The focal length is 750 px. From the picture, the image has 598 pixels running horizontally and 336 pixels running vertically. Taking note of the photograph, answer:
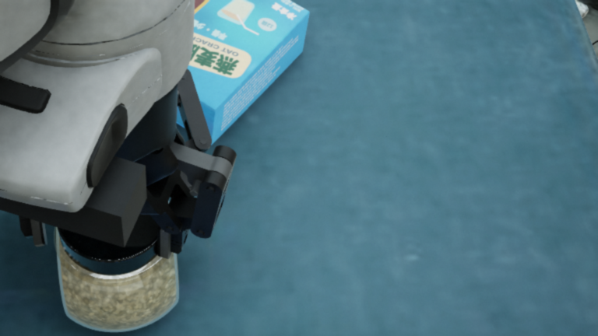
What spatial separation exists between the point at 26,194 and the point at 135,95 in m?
0.06

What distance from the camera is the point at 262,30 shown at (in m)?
0.62

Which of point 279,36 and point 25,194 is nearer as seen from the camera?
point 25,194

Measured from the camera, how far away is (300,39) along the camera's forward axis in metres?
0.66

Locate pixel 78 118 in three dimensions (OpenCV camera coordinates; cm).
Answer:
(-7.9, -1.8, 27.1)

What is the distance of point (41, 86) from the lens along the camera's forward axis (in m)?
0.27

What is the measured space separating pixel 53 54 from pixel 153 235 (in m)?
0.19

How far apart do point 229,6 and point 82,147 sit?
383 millimetres

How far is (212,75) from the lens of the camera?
1.920 ft

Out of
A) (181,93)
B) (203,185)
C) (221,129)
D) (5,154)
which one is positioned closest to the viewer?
(5,154)

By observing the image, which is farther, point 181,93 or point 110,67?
point 181,93

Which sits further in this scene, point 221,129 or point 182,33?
point 221,129

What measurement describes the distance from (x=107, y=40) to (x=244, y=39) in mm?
346

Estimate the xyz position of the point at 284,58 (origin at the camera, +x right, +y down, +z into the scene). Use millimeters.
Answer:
(-12, -94, 647)

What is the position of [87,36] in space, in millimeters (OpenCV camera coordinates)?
(-75, -46, 267)

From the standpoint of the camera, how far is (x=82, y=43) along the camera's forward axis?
26.8 centimetres

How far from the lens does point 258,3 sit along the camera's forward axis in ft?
2.08

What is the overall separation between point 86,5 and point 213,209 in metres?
0.16

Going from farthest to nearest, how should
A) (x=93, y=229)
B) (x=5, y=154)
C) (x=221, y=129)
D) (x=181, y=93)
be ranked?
(x=221, y=129) > (x=181, y=93) > (x=93, y=229) > (x=5, y=154)

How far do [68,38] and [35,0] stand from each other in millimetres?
53

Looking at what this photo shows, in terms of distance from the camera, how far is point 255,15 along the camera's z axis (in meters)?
0.63

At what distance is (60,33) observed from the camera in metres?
0.26

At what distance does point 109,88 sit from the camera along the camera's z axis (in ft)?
0.90
